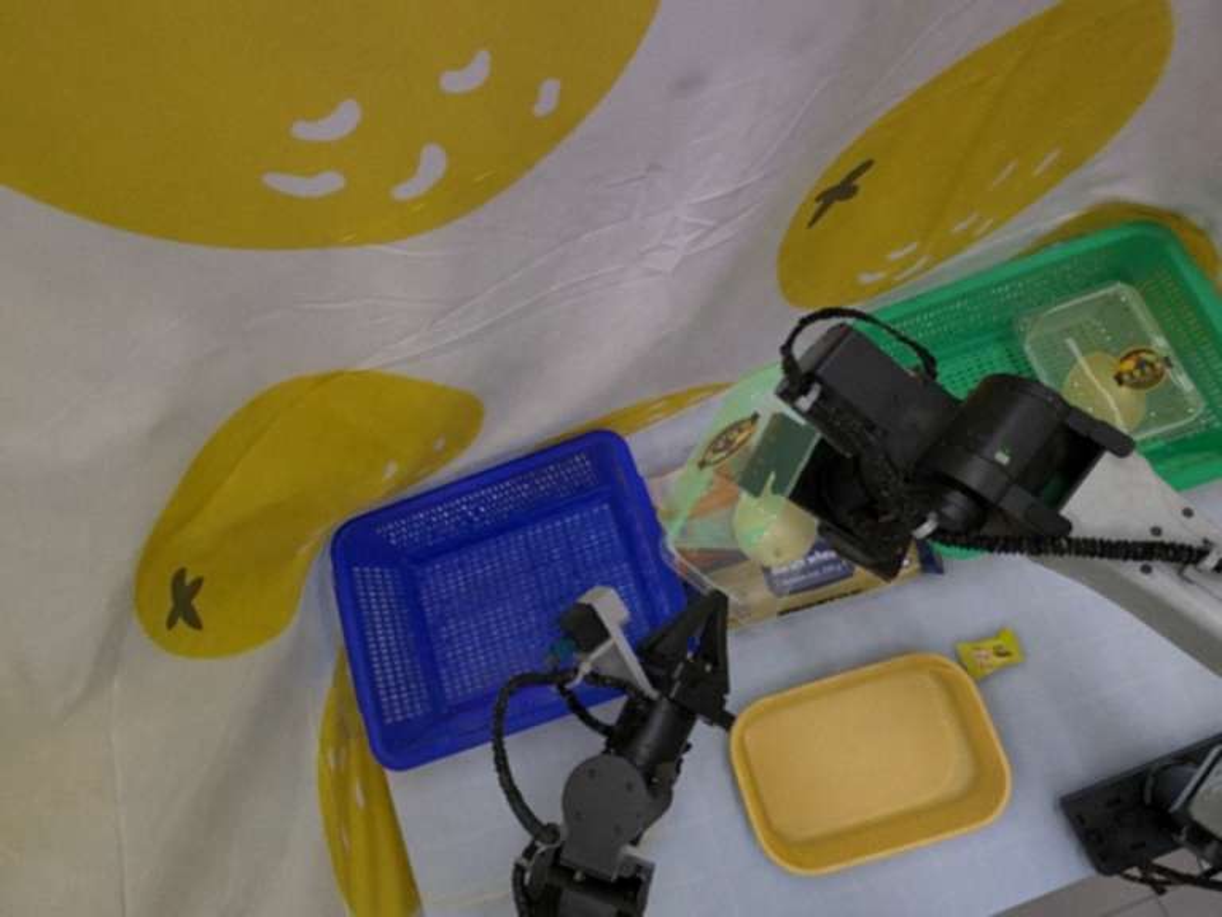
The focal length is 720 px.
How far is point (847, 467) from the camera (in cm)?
48.8
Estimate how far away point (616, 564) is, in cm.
82.9
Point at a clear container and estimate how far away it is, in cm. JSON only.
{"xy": [1095, 316], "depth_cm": 75.1}
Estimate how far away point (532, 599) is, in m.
0.83
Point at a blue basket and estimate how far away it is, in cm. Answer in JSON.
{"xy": [411, 749], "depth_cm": 72.3}
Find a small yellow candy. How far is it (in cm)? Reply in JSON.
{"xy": [987, 658], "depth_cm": 74.2}
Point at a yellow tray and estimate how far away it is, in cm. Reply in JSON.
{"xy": [864, 736], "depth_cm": 75.0}
